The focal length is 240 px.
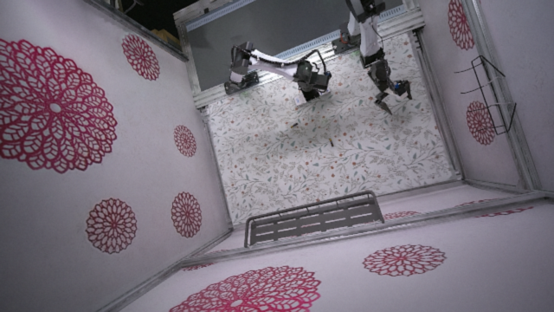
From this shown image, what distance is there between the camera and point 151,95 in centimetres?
109.2

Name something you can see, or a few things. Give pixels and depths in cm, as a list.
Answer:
- dark grey wall shelf [370, 201]: 84.0 cm

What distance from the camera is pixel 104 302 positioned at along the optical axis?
0.671m

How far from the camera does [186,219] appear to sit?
1.092 meters

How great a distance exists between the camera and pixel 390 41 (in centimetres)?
113.6

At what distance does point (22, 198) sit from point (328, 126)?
3.618ft

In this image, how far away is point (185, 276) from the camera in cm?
83.0

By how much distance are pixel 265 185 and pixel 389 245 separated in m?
0.752

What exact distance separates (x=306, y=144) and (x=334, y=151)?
143 mm

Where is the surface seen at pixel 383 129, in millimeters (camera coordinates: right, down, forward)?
(508, -125, 1141)

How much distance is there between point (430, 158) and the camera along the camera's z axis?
1.087 meters

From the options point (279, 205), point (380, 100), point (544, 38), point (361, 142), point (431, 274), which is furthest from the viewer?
point (279, 205)

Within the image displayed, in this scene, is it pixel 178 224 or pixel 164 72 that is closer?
pixel 178 224

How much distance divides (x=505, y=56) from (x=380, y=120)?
0.500 m

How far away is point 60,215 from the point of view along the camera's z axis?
63.2 cm

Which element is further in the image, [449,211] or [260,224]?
[260,224]

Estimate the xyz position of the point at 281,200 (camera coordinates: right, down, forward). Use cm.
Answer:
(2.5, 23.5, 126.8)

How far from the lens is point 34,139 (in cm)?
62.3
